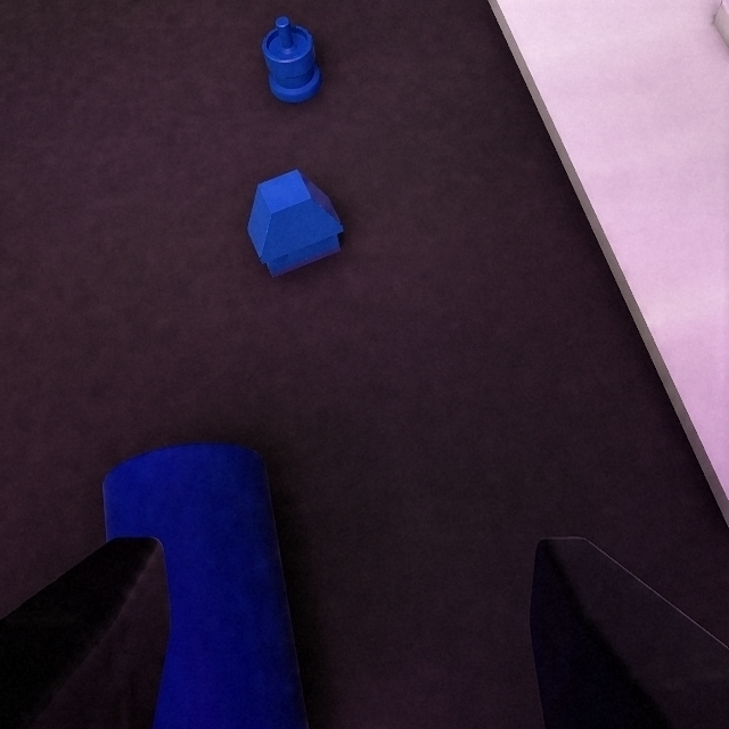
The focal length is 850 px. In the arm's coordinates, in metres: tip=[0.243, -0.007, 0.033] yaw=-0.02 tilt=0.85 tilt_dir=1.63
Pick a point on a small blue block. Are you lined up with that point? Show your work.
Small blue block: pixel (287, 231)
Spot straight below the gripper: (403, 687)
Gap right in the picture ≈ -0.024 m
Gap up in the picture ≈ 0.099 m
Picture right, in the arm's axes = (cos(yaw), sin(yaw)) = (cos(-0.02), sin(-0.02)) = (1.000, -0.020)
Picture up, in the arm's axes = (-sin(yaw), cos(yaw)) = (0.020, 1.000)
Move = gap right * picture right + gap up * picture up = -0.024 * (1.000, -0.020) + 0.099 * (0.020, 1.000) = (-0.022, 0.099) m
Goal = tip + move = (0.243, -0.007) + (-0.022, 0.099) = (0.221, 0.092) m
Length of the move = sqrt((-0.022)^2 + 0.099^2) = 0.101 m
Lined up (within 0.02 m)? 0.101 >= 0.02, so no
